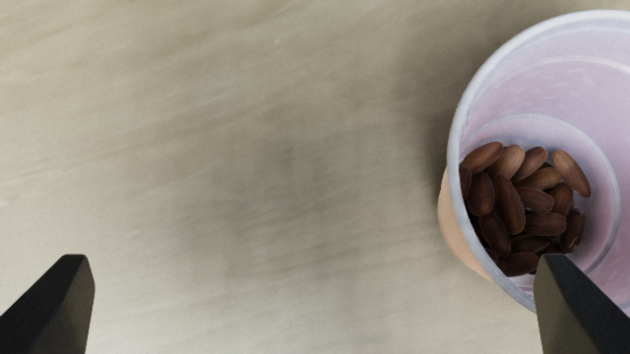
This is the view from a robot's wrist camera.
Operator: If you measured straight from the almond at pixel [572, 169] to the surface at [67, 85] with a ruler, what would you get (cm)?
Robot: roughly 22.9cm
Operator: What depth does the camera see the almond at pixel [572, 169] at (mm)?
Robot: roughly 298mm
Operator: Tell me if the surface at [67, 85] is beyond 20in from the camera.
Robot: no
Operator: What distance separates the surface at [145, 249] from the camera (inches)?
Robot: roughly 12.8in
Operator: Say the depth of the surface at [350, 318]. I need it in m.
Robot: roughly 0.321m
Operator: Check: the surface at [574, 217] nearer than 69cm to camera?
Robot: yes
